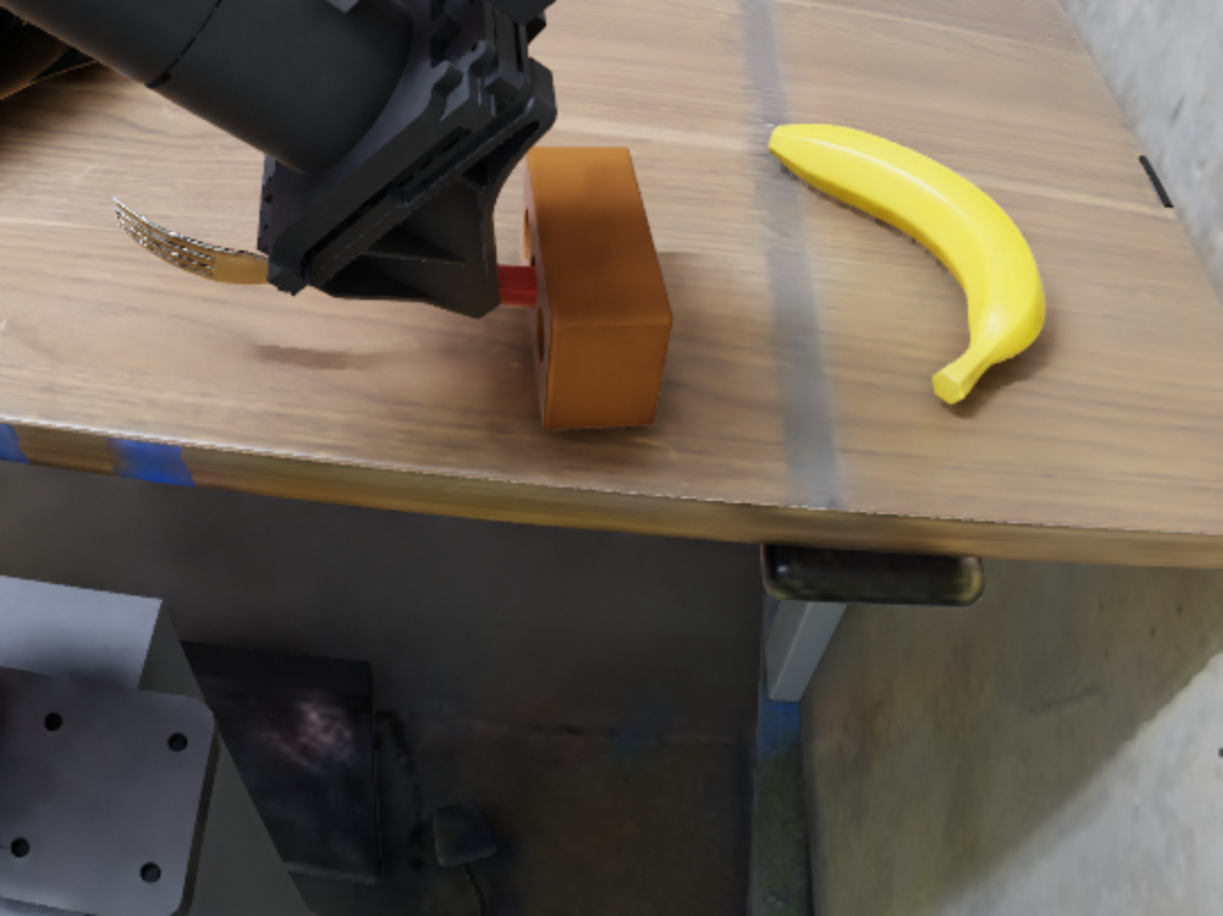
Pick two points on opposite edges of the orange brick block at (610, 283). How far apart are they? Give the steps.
Actual span ≈ 4.3 cm
Endpoints: (537, 293), (663, 277)
Apparent span = √((663 − 537)² + (293 − 277)²) = 127 px
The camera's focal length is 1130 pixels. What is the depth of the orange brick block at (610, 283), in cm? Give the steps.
Depth = focal length × actual span ÷ apparent span = 1130 × 4.3 ÷ 127 = 38.3 cm
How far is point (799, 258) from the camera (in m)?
0.487
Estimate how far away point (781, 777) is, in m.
1.195
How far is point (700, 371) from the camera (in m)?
0.426
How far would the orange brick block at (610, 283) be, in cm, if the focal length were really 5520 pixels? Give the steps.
Depth = focal length × actual span ÷ apparent span = 5520 × 4.3 ÷ 127 = 186.9 cm
